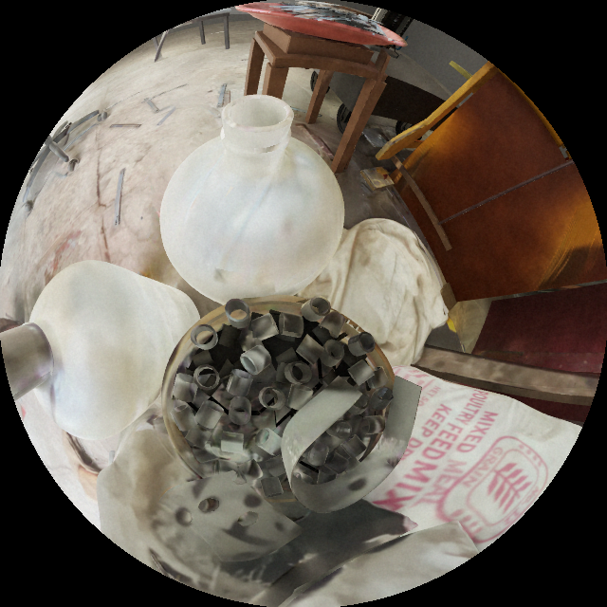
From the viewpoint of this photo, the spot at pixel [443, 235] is 61.9 cm away.
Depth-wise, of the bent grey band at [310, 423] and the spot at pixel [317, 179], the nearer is the bent grey band at [310, 423].
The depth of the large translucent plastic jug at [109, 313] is 18.1 cm.
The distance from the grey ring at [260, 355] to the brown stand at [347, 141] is 65.2 cm.
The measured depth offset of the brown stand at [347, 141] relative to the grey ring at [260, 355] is 29.4 cm.
